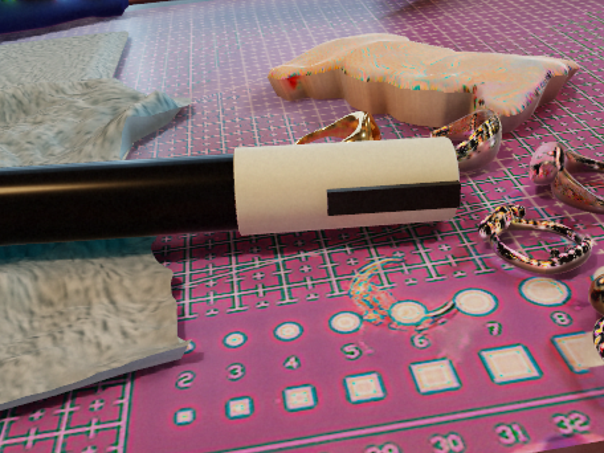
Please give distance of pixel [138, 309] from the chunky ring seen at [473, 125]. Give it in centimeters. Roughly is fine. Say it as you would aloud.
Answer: ten centimetres
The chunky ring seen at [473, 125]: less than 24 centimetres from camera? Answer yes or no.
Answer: yes
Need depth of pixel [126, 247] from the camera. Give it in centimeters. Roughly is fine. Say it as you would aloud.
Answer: sixteen centimetres
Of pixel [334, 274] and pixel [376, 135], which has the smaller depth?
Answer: pixel [334, 274]
